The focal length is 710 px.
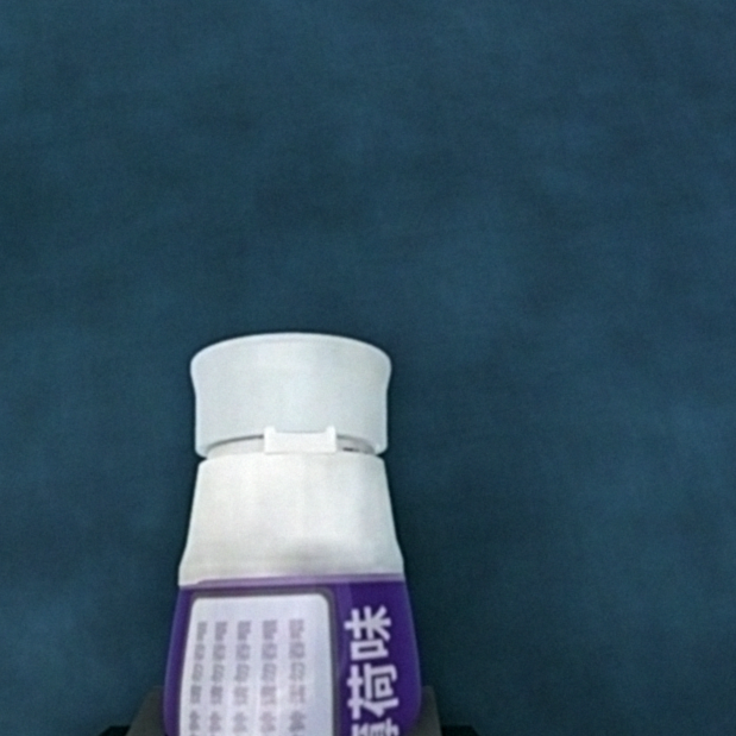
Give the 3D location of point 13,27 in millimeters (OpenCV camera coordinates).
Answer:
(-91, -87, 180)

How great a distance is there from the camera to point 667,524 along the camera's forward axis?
0.135 m

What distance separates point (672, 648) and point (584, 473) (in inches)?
1.33

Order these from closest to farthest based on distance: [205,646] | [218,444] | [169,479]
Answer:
[205,646], [218,444], [169,479]

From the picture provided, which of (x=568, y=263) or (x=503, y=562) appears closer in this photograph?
(x=503, y=562)

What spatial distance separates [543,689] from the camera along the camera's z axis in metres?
0.124

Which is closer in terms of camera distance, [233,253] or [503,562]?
[503,562]

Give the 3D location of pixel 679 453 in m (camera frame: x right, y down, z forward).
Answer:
(0.062, 0.017, 0.140)

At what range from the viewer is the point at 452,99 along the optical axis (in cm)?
17.2

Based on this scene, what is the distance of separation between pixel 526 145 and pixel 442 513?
9.0 cm

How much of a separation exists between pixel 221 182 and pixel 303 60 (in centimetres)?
4.1

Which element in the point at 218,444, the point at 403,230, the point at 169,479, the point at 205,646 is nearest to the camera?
the point at 205,646

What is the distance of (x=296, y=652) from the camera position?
87mm

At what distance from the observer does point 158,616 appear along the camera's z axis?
0.129 meters

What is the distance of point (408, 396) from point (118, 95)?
10.4 cm

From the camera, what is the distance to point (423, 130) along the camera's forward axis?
6.64 inches

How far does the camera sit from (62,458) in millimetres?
139

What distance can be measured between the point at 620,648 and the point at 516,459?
3.8 centimetres

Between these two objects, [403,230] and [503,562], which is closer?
[503,562]

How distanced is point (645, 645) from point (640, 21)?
0.152m

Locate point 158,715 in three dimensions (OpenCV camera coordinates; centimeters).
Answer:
(-2.8, 4.6, 9.5)

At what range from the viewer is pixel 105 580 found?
13.1 centimetres

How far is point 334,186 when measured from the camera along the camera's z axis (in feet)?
0.534
